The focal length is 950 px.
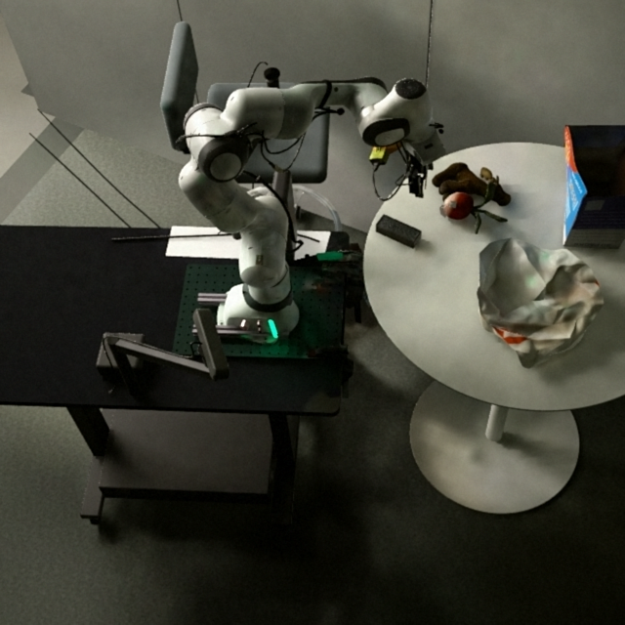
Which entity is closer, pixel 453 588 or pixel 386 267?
pixel 386 267

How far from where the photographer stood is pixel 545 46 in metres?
2.875

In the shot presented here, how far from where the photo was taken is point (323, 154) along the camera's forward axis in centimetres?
317.4

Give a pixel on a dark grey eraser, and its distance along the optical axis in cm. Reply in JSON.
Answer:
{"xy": [406, 230], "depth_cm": 266.2}

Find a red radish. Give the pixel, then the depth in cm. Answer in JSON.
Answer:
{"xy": [464, 206], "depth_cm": 264.9}

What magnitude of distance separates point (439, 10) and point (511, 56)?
26.5cm

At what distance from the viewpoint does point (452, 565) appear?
10.654 feet

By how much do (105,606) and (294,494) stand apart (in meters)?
0.751

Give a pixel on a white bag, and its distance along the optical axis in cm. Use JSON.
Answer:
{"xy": [543, 322], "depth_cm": 246.0}

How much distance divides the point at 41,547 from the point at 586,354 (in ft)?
6.674

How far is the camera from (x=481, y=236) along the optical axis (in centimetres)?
267.4

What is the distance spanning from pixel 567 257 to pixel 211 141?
1.032 metres

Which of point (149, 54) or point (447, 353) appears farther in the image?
point (149, 54)

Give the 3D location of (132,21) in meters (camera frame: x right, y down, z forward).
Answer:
(-0.708, -1.141, 3.722)

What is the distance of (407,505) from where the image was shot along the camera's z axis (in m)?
3.377

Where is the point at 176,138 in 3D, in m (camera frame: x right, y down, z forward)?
(-0.438, -0.560, 3.047)

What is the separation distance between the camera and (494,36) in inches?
115.64

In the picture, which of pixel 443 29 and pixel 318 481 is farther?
pixel 318 481

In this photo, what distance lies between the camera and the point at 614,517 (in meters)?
3.315

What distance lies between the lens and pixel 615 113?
2.945m
